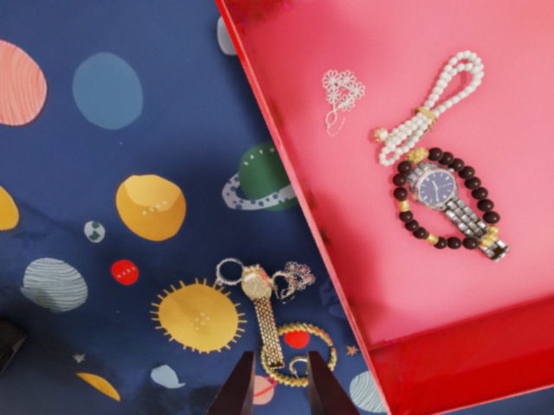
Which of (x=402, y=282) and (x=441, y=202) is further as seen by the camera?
(x=402, y=282)

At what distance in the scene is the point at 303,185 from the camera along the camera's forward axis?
15.2 cm

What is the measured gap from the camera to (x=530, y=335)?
152mm

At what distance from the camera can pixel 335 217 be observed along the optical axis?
0.157 meters

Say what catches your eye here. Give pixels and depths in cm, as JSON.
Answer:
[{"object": "silver wristwatch", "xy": [440, 185], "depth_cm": 14.0}, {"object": "silver filigree earring", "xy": [332, 82], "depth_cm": 13.1}, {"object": "gold bangle", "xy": [276, 376], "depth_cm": 19.2}, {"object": "gold wristwatch", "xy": [260, 288], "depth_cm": 16.7}, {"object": "dark bead bracelet", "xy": [441, 156], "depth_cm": 13.6}, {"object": "white pearl necklace", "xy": [427, 115], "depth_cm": 12.9}]

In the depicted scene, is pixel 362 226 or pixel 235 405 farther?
pixel 362 226

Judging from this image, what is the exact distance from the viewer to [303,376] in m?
0.199

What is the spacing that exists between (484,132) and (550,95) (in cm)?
3.6

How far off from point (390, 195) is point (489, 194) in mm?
60

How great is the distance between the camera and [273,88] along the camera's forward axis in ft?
0.447

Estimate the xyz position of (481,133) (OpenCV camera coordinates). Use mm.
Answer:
(119, -43, 139)

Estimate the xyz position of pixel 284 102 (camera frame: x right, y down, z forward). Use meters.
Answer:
(0.004, -0.061, 0.138)

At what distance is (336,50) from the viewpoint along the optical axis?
0.130 m

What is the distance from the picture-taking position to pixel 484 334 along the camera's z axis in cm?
16.4

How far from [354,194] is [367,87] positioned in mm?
61

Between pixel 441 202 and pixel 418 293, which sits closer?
pixel 441 202

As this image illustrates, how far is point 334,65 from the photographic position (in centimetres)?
13.2

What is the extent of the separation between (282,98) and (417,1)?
0.270 ft
